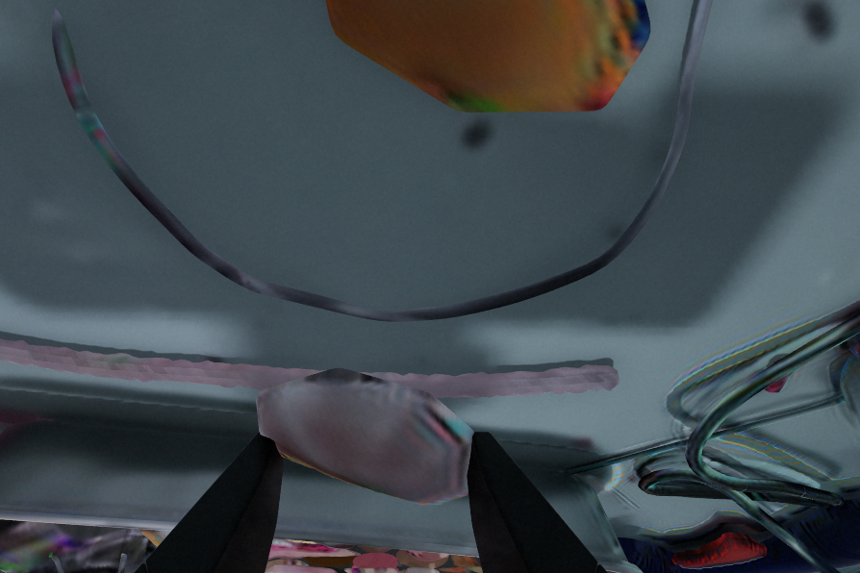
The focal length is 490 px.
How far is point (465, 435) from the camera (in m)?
0.10
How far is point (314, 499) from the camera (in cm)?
17.6
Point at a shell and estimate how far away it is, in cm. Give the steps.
Pixel: (390, 454)
Edges: (255, 400), (469, 461)
Apparent size = √((469 − 255)² + (461 − 400)²) = 223 px
Physical size ≈ 4.5 cm
Depth = focal length × physical size ÷ apparent size = 490 × 4.5 ÷ 223 = 9.9 cm
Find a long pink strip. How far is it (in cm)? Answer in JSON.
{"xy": [18, 349], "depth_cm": 15.3}
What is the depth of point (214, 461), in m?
0.18
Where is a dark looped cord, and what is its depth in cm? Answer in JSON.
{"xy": [826, 342], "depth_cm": 13.5}
